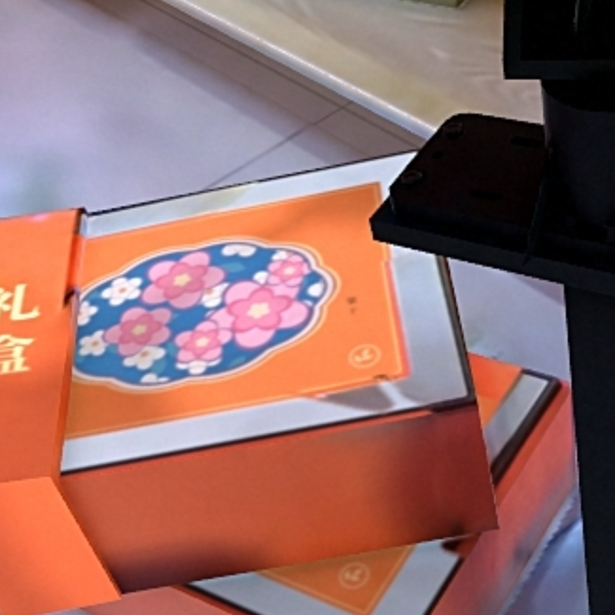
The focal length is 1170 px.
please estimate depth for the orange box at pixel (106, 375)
74.4 cm
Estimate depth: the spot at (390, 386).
68.3 cm
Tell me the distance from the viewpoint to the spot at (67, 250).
83.8 cm
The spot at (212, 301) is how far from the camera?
77.8 cm
